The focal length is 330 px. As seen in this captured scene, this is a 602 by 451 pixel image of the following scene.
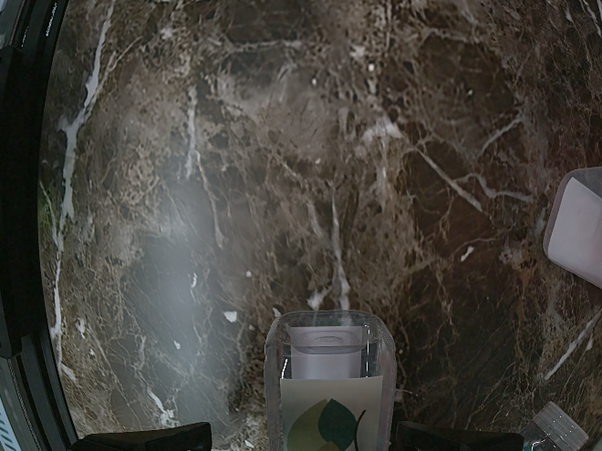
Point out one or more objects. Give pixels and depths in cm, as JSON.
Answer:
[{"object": "clear plastic bottle", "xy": [339, 443], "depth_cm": 10.3}]

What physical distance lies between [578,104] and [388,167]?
137 mm

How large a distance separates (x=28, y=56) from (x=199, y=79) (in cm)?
15.1

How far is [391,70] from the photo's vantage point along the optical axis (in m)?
0.15

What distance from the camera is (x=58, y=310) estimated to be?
0.534 feet

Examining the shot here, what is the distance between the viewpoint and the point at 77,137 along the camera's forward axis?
0.513 ft

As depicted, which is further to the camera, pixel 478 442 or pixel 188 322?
pixel 188 322

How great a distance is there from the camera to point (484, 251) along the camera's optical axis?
0.15 metres

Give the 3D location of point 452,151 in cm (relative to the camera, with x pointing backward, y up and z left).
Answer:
(-14.8, 3.7, -7.5)

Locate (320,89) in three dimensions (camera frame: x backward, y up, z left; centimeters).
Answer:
(-14.9, 6.5, -0.9)

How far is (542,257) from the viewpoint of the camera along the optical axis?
0.15 m

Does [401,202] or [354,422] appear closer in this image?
[354,422]

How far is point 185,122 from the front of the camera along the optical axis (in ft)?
0.50

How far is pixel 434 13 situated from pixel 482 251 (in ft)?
0.43

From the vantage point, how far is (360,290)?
15.3 centimetres

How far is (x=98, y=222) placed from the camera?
0.16 metres

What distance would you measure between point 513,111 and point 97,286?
0.820 ft
